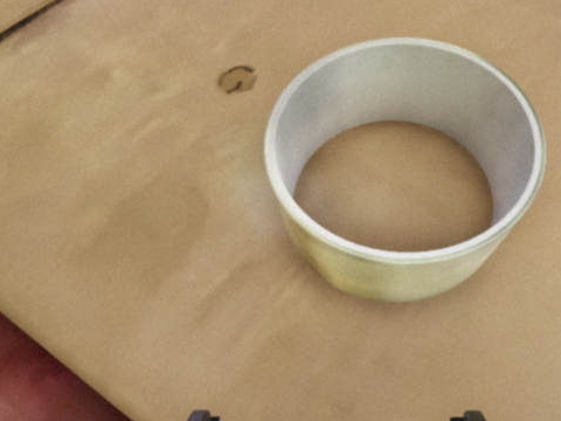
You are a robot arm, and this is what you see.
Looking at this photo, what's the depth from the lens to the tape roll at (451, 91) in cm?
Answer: about 17.3 cm
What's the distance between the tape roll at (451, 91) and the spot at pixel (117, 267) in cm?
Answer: about 14.7 cm
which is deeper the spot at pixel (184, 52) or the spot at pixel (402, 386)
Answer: the spot at pixel (184, 52)
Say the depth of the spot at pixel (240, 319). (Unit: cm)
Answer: about 17.6 cm
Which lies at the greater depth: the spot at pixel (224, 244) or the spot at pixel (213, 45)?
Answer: the spot at pixel (213, 45)
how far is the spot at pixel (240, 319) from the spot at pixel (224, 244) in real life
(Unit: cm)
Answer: about 3.0 cm
